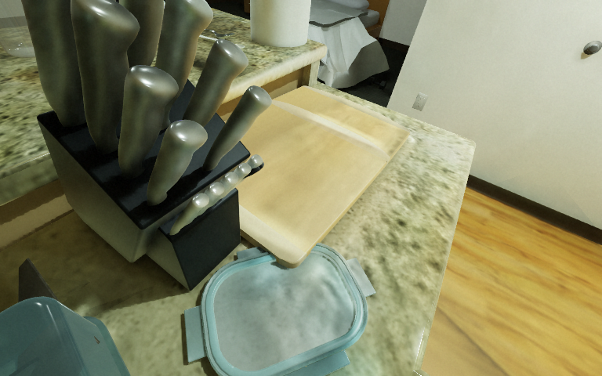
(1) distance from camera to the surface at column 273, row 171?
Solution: about 0.469 m
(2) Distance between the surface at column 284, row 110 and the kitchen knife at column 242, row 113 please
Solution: about 0.483 m
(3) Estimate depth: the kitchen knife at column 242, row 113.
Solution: about 0.167 m
